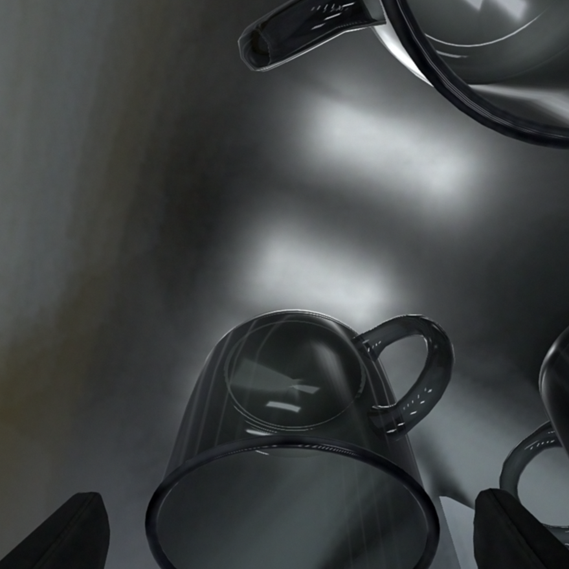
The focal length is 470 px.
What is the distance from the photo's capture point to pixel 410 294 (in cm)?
11.7

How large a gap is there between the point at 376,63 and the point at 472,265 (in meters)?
0.051

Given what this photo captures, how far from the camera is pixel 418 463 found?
0.146 m

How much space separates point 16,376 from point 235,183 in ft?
0.283

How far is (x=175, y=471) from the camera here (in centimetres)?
7.9

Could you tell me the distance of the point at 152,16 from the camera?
0.090 metres

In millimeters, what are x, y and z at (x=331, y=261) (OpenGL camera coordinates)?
(11, 6, -113)

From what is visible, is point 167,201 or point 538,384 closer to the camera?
point 167,201

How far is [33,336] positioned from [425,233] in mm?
105

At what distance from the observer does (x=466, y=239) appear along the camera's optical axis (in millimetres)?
110

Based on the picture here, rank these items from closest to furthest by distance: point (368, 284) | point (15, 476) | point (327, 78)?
point (327, 78)
point (368, 284)
point (15, 476)

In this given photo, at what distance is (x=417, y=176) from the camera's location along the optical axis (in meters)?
0.103

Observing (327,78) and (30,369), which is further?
(30,369)

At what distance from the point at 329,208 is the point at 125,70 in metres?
0.051

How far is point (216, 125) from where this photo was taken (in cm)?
9.9

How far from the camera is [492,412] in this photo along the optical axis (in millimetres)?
135

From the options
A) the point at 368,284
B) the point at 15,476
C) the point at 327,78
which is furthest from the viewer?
the point at 15,476

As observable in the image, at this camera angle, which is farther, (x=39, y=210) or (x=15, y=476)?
(x=15, y=476)

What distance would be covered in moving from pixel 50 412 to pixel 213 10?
11.8 centimetres

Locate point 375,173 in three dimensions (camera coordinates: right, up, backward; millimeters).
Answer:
(20, 24, -103)

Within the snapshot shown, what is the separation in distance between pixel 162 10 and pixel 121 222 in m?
0.045

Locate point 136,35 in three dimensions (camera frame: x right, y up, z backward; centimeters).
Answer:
(-2.9, 4.8, -9.2)

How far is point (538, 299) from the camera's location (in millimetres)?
117
